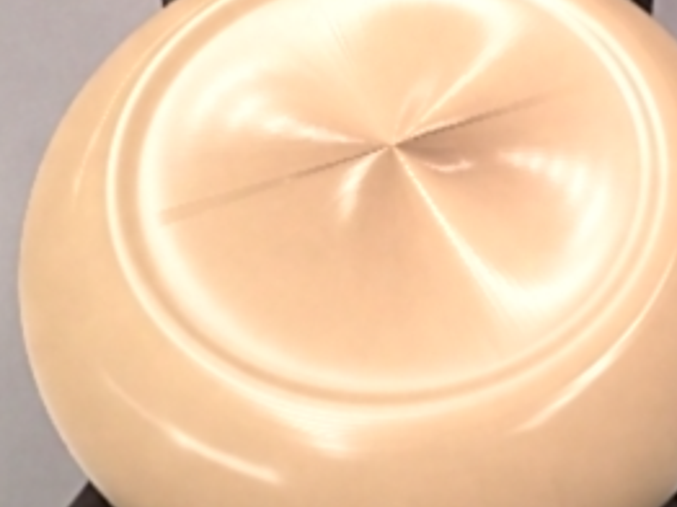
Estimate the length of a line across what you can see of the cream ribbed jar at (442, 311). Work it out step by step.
Real span: about 9.1 cm
Endpoints: (115, 49), (671, 494)
Apparent span = sqrt((671 - 115)^2 + (494 - 49)^2) = 712 px
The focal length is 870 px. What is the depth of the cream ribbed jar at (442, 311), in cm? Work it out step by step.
Distance = focal length * real span / apparent span = 870 * 9.1 / 712 = 11.1 cm
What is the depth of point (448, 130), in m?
0.11
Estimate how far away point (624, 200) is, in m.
0.11
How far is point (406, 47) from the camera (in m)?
0.12
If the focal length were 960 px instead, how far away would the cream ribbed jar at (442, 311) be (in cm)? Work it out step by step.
Distance = focal length * real span / apparent span = 960 * 9.1 / 712 = 12.3 cm
